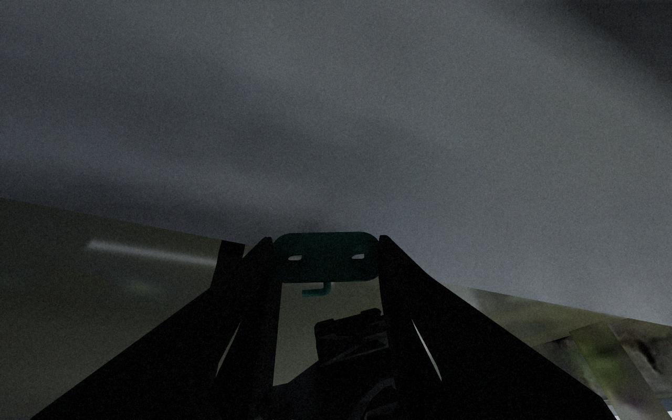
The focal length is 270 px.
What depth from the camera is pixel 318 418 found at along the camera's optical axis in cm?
21.1

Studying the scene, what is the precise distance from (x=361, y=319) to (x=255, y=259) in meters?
0.195

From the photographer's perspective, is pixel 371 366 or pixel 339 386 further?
pixel 371 366

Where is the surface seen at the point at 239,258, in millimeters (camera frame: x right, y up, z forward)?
(-209, -105, 577)

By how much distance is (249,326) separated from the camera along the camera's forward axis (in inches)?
3.68

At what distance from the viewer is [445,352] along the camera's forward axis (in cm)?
5.5

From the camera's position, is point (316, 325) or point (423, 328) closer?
point (423, 328)

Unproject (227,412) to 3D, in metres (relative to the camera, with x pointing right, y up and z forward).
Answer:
(-0.033, -0.061, 0.081)

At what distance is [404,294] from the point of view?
0.260 ft

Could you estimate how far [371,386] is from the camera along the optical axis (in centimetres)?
14.7

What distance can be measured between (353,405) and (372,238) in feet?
0.380

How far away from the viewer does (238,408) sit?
82mm

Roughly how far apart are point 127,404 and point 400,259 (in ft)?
0.237

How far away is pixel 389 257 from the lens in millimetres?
93

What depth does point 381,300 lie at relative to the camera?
10.7 cm

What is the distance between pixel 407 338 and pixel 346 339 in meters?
0.092

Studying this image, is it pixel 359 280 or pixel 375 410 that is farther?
pixel 375 410
